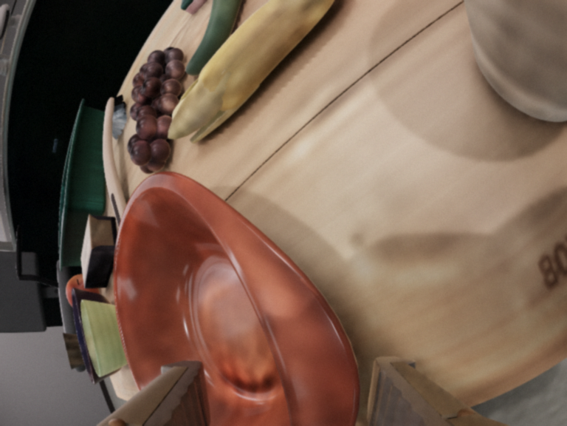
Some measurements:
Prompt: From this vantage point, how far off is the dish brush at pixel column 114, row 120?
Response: about 12.0 in

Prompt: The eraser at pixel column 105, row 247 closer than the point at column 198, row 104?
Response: no

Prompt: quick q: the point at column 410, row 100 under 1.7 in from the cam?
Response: no

